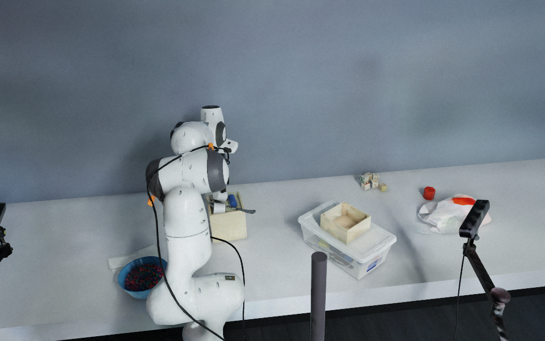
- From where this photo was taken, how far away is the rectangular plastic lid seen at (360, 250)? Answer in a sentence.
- The rectangular plastic lid seen at (360, 250) sits about 1.41 m away.
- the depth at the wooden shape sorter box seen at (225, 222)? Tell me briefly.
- Approximately 1.61 m.
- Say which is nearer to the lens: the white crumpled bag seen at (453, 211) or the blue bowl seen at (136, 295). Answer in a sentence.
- It looks like the blue bowl is nearer.
